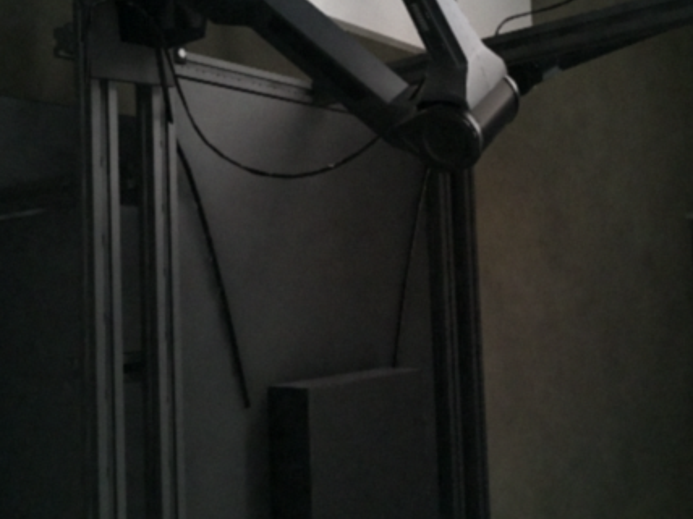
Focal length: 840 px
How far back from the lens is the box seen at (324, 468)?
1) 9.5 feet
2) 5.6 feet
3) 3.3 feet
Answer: 3
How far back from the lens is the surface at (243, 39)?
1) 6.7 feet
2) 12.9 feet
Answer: 1
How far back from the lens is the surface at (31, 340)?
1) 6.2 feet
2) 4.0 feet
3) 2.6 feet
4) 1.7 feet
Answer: 2
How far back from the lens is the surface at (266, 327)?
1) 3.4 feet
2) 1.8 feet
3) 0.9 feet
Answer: 1
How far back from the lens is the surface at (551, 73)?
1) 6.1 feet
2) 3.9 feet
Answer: 2
